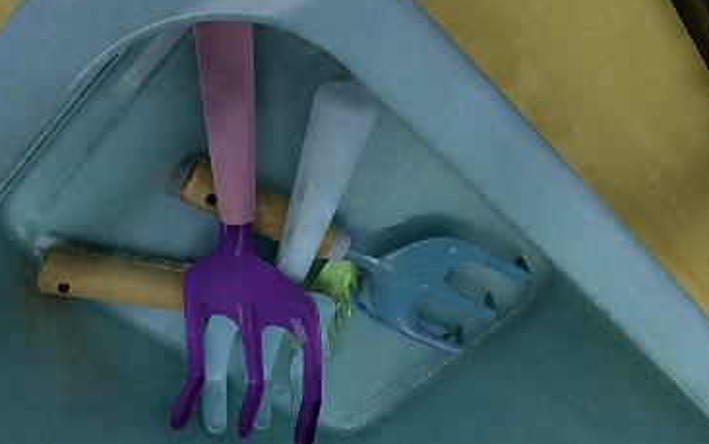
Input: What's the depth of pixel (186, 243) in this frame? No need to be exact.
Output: It's 30 centimetres away.
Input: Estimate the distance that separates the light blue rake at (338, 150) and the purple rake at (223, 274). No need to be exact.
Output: Best guess: 9 centimetres.
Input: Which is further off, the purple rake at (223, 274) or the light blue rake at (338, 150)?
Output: The purple rake is the farther one.
